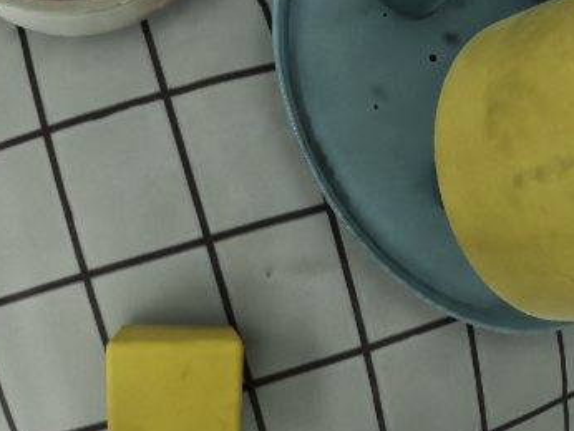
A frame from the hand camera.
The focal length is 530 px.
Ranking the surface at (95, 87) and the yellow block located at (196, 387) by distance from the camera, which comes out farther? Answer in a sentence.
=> It would be the surface at (95, 87).
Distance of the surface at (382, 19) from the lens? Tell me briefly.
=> Depth: 17.2 cm.
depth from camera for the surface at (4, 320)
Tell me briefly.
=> Around 14.6 cm.
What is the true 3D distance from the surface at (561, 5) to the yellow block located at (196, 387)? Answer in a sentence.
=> They're about 11.5 cm apart.
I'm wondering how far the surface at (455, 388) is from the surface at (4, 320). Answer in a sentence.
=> It's about 15.2 cm.
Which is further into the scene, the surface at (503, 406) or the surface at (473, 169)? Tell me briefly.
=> the surface at (503, 406)
